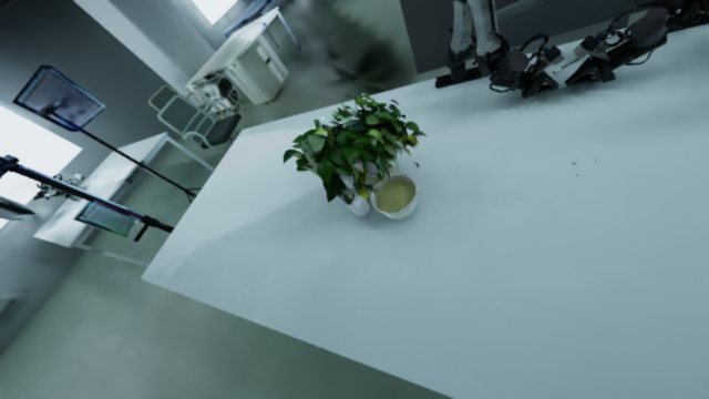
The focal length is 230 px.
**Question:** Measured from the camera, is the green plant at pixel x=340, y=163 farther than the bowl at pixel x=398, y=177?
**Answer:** no

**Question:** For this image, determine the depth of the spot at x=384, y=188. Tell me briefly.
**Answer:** Its depth is about 84.6 cm.

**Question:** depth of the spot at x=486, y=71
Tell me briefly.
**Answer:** Estimated at 80.9 cm.

